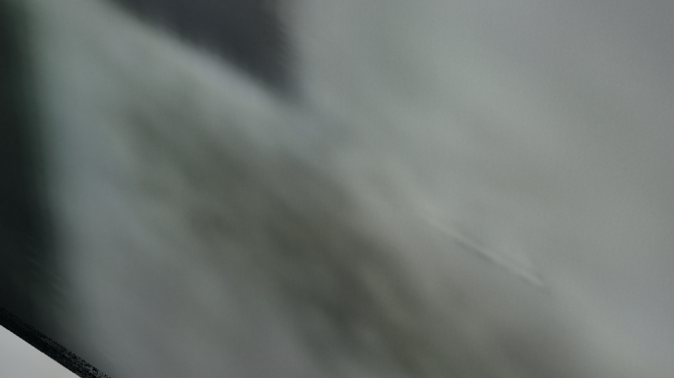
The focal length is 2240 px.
Measured in 3D, the distance from the point at (659,147) to the point at (173,342) is 1.71 meters.
The distance from the point at (263,354) to the point at (106,212) is 0.46 meters.
The camera is separated from the point at (659,147) by 3.58 meters.
From the lens, the point at (173,342) is about 4.99 meters away.
The point at (569,362) lies at roughly 4.07 meters from the camera.
